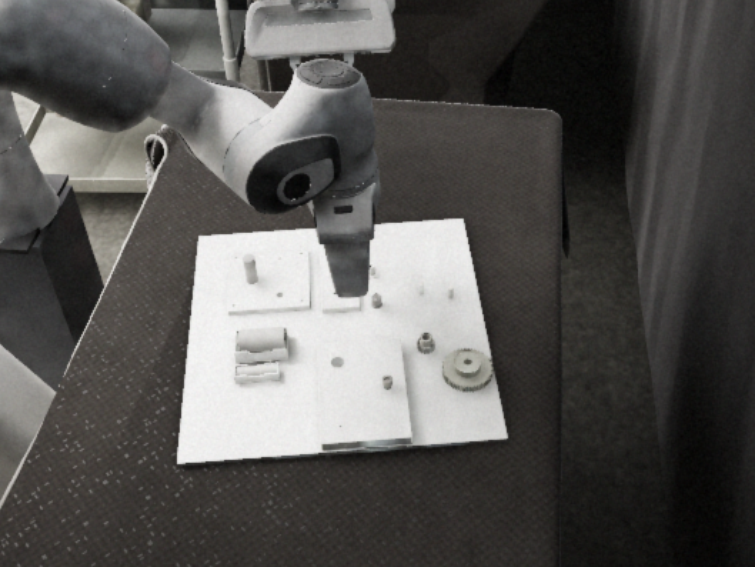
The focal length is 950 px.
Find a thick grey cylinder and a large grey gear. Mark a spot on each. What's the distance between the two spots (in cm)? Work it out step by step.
Thick grey cylinder: at (254, 336), depth ≈ 118.8 cm
Large grey gear: at (467, 364), depth ≈ 116.2 cm
Offset in the image plane ≈ 26.5 cm
Depth offset = 118.8 - 116.2 = 2.6 cm
Distance = √(offset in the image plane² + depth offset²) = √(26.5² + 2.6²) = 26.6 cm
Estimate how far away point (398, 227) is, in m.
1.38
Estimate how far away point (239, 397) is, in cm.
116.0
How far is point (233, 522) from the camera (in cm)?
104.6
